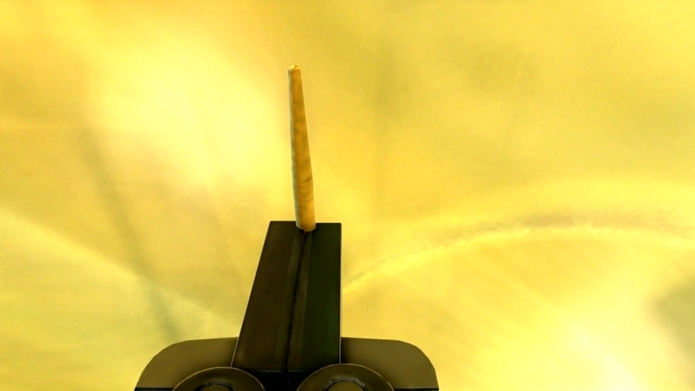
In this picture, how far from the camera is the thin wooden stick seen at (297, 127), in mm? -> The thin wooden stick seen at (297, 127) sits about 82mm away.
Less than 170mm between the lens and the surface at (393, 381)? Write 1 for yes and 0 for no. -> 1
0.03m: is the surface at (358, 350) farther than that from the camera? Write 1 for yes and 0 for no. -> 1
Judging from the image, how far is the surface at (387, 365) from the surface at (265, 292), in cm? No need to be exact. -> It comes to 2cm.
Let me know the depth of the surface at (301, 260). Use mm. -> Maybe 90mm.
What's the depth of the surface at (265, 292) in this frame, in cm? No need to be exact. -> About 8cm from the camera.
